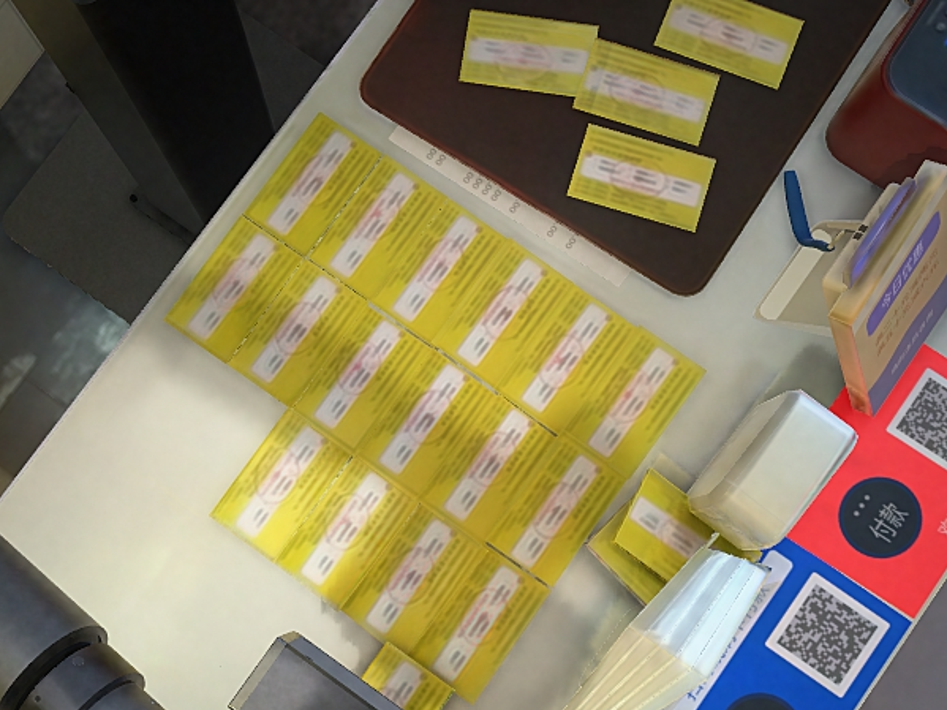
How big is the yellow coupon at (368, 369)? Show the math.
Physical span ~ 9.2 cm
Endpoints: (322, 435), (399, 326)
Span in pixels = sqrt((399 - 322)**2 + (435 - 326)**2) = 133 px
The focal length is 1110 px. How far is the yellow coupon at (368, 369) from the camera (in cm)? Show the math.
Distance = focal length * physical span / span in pixels = 1110 * 9.2 / 133 = 76.8 cm
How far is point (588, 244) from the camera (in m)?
0.761
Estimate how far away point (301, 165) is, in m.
0.775
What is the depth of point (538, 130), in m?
0.770
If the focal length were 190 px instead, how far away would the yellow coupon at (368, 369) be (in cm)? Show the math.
Distance = focal length * physical span / span in pixels = 190 * 9.2 / 133 = 13.1 cm
